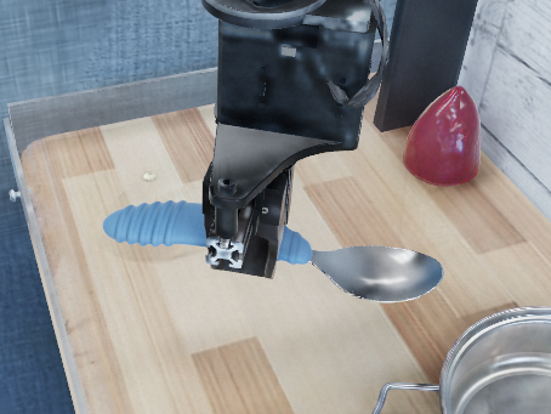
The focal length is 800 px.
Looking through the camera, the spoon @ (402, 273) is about 12 inches away.
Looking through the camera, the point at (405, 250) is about 12 inches away.
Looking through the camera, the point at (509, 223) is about 16 inches away.
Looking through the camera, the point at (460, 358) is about 13 inches away.
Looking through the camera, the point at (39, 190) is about 16 inches away.
